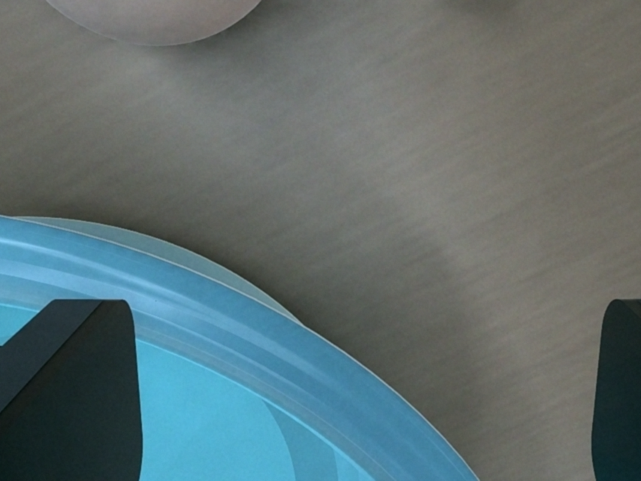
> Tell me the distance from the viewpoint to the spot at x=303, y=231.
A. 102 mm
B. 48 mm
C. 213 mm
C
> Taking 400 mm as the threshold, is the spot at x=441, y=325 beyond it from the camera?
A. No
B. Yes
A
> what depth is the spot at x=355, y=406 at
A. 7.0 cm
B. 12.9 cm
B
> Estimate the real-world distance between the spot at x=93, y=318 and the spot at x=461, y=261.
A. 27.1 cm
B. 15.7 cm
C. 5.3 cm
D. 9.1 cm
B
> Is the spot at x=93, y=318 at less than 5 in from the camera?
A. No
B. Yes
B
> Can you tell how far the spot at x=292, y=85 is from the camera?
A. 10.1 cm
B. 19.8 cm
B
